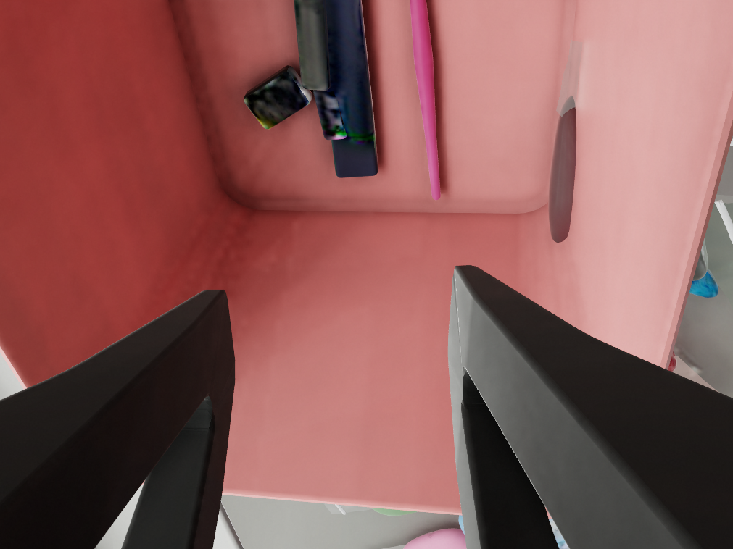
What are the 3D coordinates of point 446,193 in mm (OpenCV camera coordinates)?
(27, -27, 252)

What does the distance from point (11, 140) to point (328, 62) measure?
9.0 centimetres

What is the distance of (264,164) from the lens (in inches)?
10.03

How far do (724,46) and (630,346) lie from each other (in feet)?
0.240

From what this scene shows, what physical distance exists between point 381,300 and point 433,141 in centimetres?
5.2

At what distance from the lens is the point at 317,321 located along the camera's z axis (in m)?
0.230

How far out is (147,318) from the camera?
222mm

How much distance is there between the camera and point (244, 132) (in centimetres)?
24.7

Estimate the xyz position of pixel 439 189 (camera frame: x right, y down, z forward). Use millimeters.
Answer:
(24, -28, 245)

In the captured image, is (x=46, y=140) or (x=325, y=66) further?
(x=325, y=66)

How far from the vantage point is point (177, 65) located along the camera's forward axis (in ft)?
0.738

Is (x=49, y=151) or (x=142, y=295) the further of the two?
(x=142, y=295)

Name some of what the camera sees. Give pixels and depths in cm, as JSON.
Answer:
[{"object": "dark blue craft knife", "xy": [353, 144], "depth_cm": 23.6}]

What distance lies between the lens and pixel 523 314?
70 millimetres

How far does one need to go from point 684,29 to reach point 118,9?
0.462 ft

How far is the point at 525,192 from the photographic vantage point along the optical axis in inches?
9.72

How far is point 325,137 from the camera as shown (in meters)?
0.234

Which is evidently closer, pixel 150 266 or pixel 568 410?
pixel 568 410
